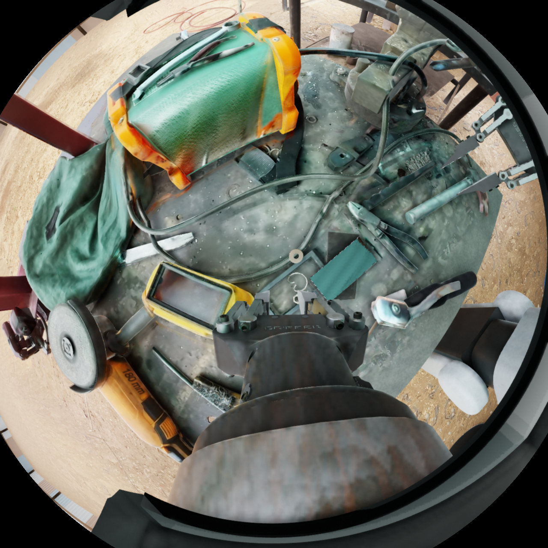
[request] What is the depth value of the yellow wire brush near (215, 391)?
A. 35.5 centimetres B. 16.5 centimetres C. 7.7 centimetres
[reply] A. 35.5 centimetres
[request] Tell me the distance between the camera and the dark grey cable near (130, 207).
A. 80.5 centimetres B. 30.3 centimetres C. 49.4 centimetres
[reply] B. 30.3 centimetres
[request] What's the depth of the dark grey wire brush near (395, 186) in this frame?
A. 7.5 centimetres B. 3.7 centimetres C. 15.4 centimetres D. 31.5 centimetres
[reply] D. 31.5 centimetres
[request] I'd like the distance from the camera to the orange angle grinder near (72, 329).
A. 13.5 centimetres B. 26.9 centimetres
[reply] B. 26.9 centimetres
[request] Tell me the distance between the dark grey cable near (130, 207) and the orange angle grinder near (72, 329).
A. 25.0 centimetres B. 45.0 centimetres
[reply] A. 25.0 centimetres
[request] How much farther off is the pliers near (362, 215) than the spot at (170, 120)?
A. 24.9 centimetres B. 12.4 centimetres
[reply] B. 12.4 centimetres
